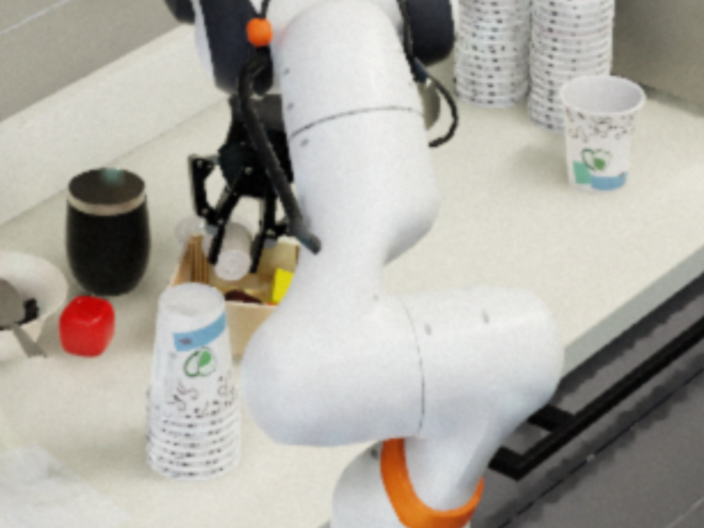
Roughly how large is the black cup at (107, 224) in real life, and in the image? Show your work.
Actual size ≈ 13.2 cm
Edges: (107, 167), (107, 298)
Size in pixels = 298 - 167 = 131 px
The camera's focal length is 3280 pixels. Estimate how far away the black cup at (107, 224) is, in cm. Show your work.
Depth = focal length · actual size / size in pixels = 3280 · 13.2 / 131 = 330.5 cm
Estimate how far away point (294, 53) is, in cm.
259.7
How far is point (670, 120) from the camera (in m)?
3.639
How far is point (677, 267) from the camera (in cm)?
337.4
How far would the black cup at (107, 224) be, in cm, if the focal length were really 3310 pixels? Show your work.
Depth = focal length · actual size / size in pixels = 3310 · 13.2 / 131 = 333.5 cm
